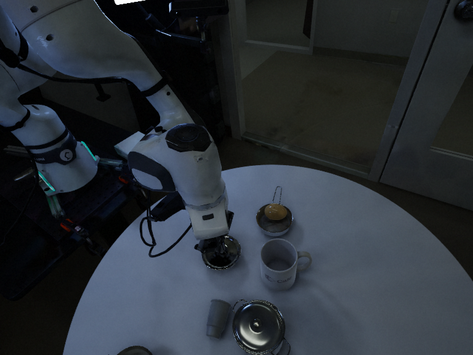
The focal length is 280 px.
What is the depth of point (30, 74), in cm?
63.9
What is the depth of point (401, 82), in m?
1.358
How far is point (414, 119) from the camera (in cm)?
143.4
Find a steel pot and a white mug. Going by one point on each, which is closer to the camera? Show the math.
Steel pot: at (278, 348), depth ≈ 53.3 cm
White mug: at (280, 264), depth ≈ 68.1 cm
Compare the depths: 53.3 < 68.1
Answer: steel pot
